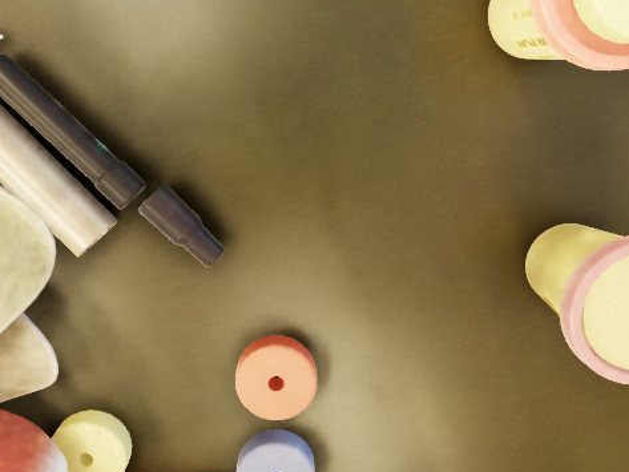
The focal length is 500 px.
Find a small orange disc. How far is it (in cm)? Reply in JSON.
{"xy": [251, 371], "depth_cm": 22.4}
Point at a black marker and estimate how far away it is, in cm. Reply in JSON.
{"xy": [63, 125], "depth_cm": 20.4}
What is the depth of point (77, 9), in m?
0.211
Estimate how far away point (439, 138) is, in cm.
22.0
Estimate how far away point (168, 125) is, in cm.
21.8
